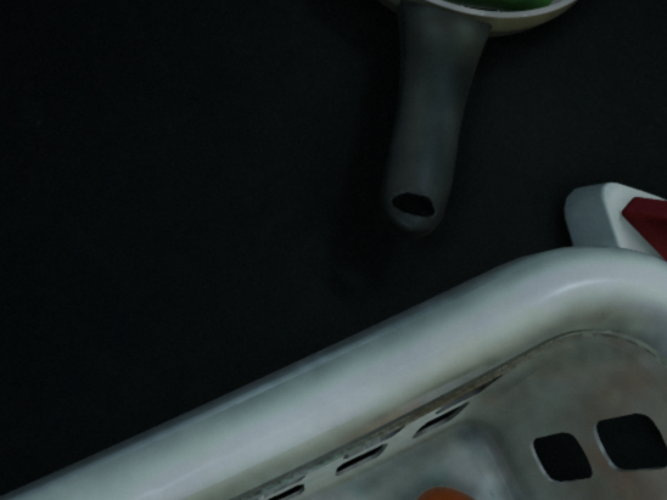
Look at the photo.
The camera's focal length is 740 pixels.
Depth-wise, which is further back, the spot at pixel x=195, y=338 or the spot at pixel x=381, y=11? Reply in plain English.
Farther: the spot at pixel x=381, y=11
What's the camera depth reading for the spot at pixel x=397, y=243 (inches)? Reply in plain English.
Estimated at 10.0 in.
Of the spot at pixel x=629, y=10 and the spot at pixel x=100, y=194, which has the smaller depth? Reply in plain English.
I'd say the spot at pixel x=100, y=194.
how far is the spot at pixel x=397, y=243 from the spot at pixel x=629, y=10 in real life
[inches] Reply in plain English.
The distance is about 6.2 in.
